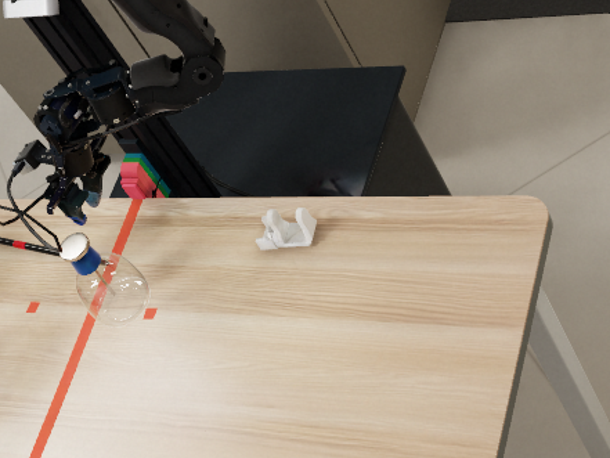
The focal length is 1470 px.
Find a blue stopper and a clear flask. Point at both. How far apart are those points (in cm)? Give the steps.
Blue stopper: at (85, 252), depth ~ 204.8 cm
Clear flask: at (116, 298), depth ~ 209.3 cm
Gap across the image ~ 7.9 cm
Depth gap = 209.3 - 204.8 = 4.5 cm
Distance = sqrt(gap across the image**2 + depth gap**2) = sqrt(7.9**2 + 4.5**2) = 9.1 cm
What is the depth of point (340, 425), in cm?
187.2
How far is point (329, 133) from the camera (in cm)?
250.5
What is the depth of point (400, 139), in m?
2.548
